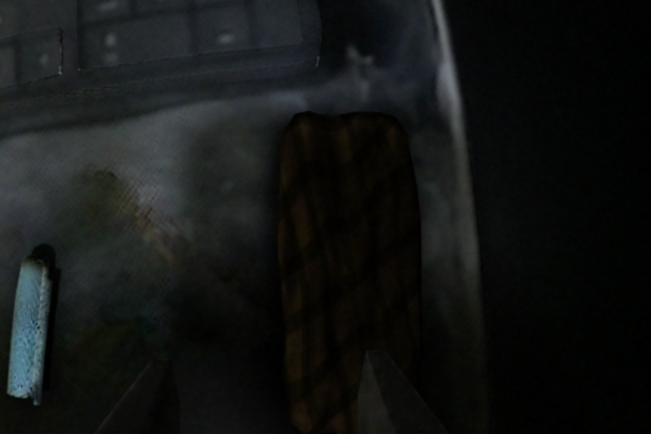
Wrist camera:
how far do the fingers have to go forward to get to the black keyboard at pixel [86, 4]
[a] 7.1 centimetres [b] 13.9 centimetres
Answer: b
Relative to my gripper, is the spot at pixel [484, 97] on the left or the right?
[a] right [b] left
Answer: a
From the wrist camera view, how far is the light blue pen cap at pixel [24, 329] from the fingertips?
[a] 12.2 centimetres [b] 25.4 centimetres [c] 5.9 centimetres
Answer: a
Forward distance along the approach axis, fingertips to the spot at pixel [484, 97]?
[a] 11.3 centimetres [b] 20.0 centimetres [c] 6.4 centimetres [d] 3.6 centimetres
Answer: a
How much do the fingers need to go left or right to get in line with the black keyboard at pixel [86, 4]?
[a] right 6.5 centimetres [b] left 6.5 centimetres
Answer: b
